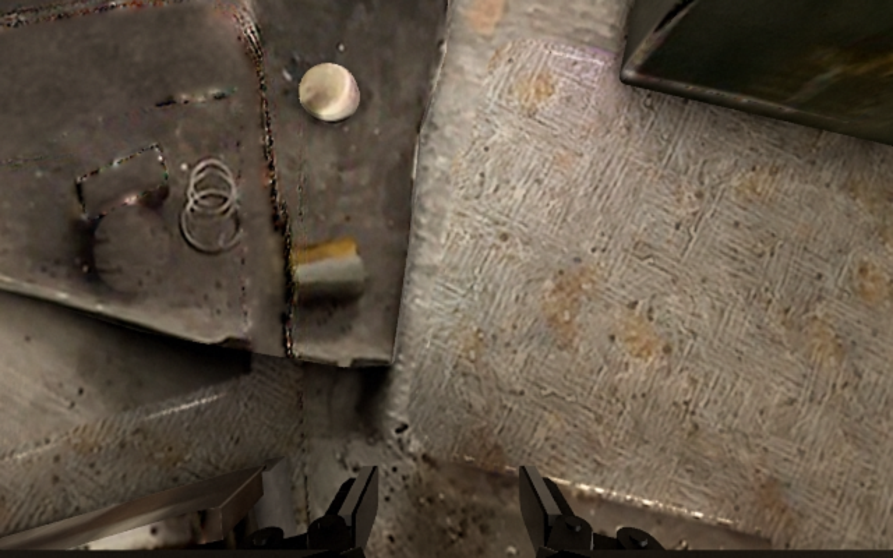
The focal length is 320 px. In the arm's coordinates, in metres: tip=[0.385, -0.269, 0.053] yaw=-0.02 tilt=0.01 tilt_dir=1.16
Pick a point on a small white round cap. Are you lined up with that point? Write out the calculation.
Small white round cap: pixel (336, 101)
Going straight down, the gripper lands at: (447, 424)
Error right in the picture ≈ -0.077 m
Error up in the picture ≈ 0.226 m
Picture right, in the arm's axes = (cos(yaw), sin(yaw)) = (cos(-0.02), sin(-0.02)) = (1.000, -0.020)
Picture up, in the arm's axes = (-sin(yaw), cos(yaw)) = (0.020, 1.000)
Move = error right · picture right + error up · picture up = -0.077 · (1.000, -0.020) + 0.226 · (0.020, 1.000) = (-0.072, 0.228) m
New position = tip + move = (0.385, -0.269) + (-0.072, 0.228) = (0.313, -0.041) m
Length of the move = √((-0.072)² + 0.228²) = 0.239 m
Lined up (within 0.02 m)? 0.239 ≥ 0.02, so no
